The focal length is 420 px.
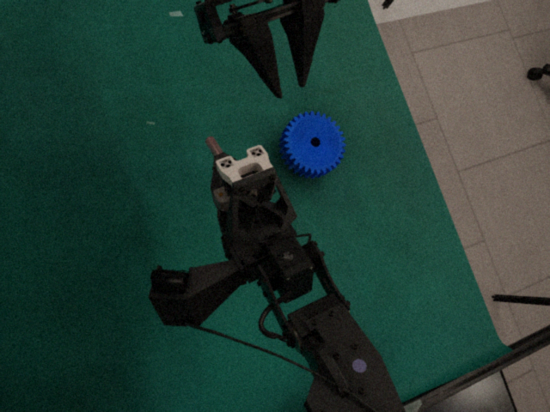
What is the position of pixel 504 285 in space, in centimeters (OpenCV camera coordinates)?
(86.0, 29.8, 156.5)

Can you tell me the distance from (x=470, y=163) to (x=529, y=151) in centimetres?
29.3

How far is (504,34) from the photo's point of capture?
5.778 ft

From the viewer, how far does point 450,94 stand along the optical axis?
5.406 feet

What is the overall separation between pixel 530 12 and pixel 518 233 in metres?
0.984

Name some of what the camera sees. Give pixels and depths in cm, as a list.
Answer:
- blue gear (309, 136): 62.1 cm

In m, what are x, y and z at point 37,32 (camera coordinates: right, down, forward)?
(-0.341, -0.250, 0.598)

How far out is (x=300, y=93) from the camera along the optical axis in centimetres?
68.0

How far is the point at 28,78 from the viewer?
0.586 metres

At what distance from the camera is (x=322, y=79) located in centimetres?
69.4

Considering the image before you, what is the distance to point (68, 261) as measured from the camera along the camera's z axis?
56.0 cm

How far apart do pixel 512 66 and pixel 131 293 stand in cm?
181.4

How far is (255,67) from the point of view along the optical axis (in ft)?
1.508

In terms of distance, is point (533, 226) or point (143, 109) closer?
point (143, 109)

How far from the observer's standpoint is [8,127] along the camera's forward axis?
56.9 cm

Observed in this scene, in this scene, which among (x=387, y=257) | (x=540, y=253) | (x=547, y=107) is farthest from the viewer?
(x=547, y=107)

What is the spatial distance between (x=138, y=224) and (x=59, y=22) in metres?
0.318

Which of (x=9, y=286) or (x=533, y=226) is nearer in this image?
(x=9, y=286)
